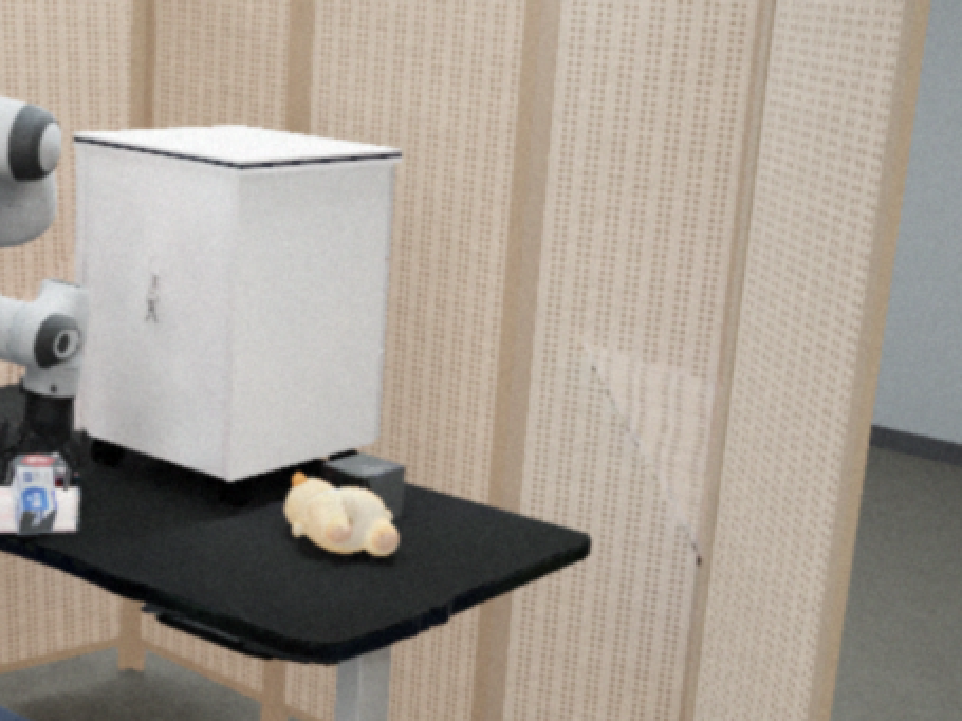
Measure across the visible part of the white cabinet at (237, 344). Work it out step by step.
Actual span ≈ 68.1 cm
Edge pixels: (237, 125), (237, 506)
Span in pixels = 506 - 125 = 381 px
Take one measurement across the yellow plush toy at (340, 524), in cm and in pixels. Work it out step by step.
Actual span ≈ 10.3 cm
Edge pixels: (334, 551), (349, 488)
Span in pixels = sqrt((349 - 334)^2 + (551 - 488)^2) = 65 px
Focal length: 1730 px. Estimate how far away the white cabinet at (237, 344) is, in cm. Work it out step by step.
Distance = focal length * actual span / span in pixels = 1730 * 68.1 / 381 = 309.2 cm
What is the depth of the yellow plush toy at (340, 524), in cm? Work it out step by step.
Distance = focal length * actual span / span in pixels = 1730 * 10.3 / 65 = 274.1 cm
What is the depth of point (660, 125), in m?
2.97
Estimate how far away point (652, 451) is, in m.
3.11
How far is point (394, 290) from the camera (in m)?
3.35
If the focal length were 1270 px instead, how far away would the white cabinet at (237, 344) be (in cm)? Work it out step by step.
Distance = focal length * actual span / span in pixels = 1270 * 68.1 / 381 = 227.0 cm
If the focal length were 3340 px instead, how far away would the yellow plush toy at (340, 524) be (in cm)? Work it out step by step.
Distance = focal length * actual span / span in pixels = 3340 * 10.3 / 65 = 529.3 cm
